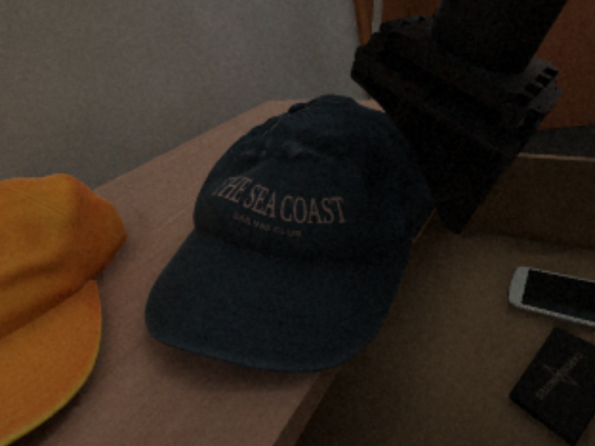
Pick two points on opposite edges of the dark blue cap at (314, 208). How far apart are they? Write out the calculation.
Real size ≈ 19.4 cm
Endpoints: (238, 365), (365, 106)
Apparent size = √((365 − 238)² + (365 − 106)²) = 288 px
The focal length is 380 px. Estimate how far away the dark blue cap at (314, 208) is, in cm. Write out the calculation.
Distance = focal length × real size / apparent size = 380 × 19.4 / 288 = 25.6 cm
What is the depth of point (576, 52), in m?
1.745
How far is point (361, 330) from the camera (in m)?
0.214
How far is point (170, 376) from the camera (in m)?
0.209
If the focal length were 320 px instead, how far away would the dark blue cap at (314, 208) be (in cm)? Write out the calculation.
Distance = focal length × real size / apparent size = 320 × 19.4 / 288 = 21.6 cm
